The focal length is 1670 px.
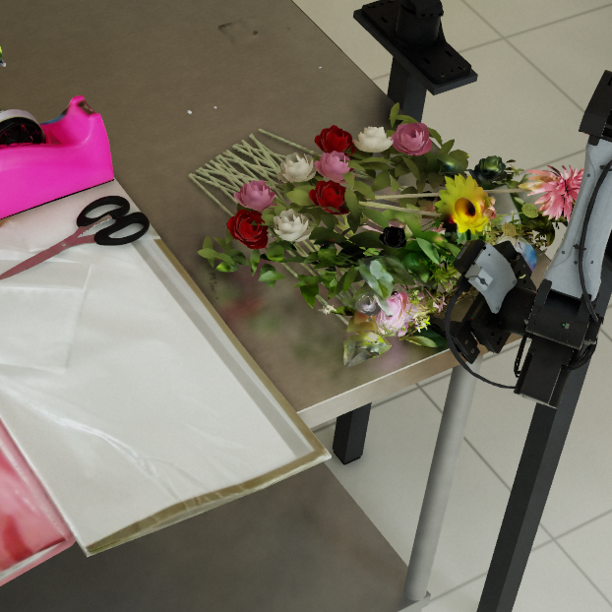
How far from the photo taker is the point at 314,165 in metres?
2.23

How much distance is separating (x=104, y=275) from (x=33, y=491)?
0.35 metres

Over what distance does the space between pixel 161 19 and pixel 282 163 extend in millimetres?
422

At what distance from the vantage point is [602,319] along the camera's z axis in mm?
1895

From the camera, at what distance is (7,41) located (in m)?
2.43

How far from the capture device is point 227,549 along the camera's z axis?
2720 mm

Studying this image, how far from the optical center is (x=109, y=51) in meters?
2.44

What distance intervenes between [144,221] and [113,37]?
1.357ft

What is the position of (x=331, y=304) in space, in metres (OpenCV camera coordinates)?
(0.032, -0.002, 2.117)

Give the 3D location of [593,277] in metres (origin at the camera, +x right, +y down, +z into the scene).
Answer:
(0.324, -0.032, 1.868)

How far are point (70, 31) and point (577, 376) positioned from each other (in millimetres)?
890

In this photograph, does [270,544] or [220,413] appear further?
[270,544]

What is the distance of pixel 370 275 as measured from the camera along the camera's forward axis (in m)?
1.98

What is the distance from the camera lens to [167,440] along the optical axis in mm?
1916

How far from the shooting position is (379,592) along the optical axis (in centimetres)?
268.4

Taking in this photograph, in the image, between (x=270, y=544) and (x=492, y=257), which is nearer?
(x=492, y=257)

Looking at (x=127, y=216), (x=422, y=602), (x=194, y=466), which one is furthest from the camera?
(x=422, y=602)

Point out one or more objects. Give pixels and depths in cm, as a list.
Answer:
- white board (51, 343): 200.3 cm
- pink tape dispenser (31, 151): 212.6 cm
- artificial flowers (473, 214): 202.0 cm
